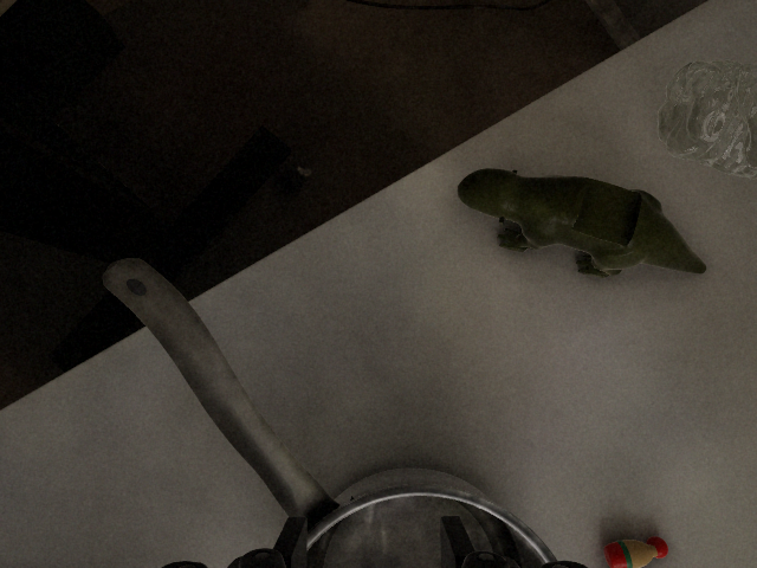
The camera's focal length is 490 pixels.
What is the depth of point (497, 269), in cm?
33.3
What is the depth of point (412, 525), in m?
0.31
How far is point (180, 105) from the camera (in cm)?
113.2
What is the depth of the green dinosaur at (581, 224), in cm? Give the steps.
Actual size ≈ 14.2 cm
Opposite edges: (459, 196), (693, 250)
Size in pixels = √((693 - 459)² + (250 - 196)²) = 240 px
Distance = focal length × actual size / size in pixels = 490 × 14.2 / 240 = 29.0 cm
